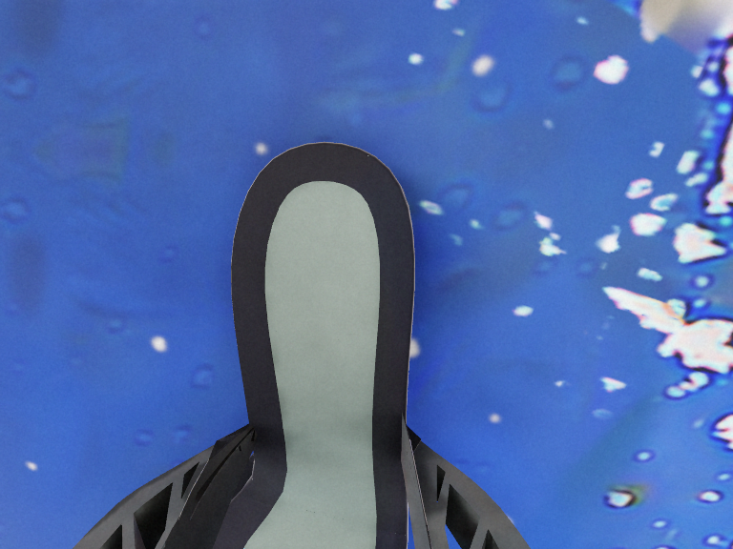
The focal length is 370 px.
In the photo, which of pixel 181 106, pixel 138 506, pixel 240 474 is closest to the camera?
pixel 138 506

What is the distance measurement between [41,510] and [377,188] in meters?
0.268

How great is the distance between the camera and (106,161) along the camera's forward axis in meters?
0.156

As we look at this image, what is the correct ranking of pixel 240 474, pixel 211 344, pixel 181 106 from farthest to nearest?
pixel 211 344, pixel 181 106, pixel 240 474

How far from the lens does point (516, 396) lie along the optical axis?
159 mm

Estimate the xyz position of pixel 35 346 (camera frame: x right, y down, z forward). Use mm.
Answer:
(-164, 36, 184)

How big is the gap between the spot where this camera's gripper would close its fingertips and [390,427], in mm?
24

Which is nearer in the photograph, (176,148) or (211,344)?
(176,148)

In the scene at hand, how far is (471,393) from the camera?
0.528ft

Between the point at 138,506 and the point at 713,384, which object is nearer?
the point at 138,506

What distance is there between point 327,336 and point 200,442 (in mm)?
122

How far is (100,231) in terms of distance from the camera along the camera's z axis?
0.164 metres

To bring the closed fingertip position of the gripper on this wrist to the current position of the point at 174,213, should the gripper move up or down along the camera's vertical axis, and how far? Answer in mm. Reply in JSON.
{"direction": "up", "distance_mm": 73}

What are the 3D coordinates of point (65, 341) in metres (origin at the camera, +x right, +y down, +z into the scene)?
(-0.147, 0.033, 0.181)

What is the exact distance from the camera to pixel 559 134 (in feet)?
0.432

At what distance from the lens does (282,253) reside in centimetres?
10.8

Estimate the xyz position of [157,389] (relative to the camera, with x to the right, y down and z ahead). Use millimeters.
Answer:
(-101, 56, 181)

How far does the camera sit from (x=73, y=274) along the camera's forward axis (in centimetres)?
17.1

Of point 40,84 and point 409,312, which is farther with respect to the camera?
point 40,84

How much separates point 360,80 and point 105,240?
0.130 metres

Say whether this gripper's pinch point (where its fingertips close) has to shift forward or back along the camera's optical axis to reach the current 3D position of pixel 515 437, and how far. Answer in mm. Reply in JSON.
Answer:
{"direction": "forward", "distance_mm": 37}

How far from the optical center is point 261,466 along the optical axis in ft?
0.422

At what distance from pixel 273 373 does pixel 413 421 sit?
0.273 feet

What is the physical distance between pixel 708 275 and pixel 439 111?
0.116 meters

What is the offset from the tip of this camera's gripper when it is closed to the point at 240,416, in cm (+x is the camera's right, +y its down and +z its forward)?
(-4.7, 2.0, 5.2)

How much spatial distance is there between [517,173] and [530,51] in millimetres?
40

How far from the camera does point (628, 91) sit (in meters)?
0.126
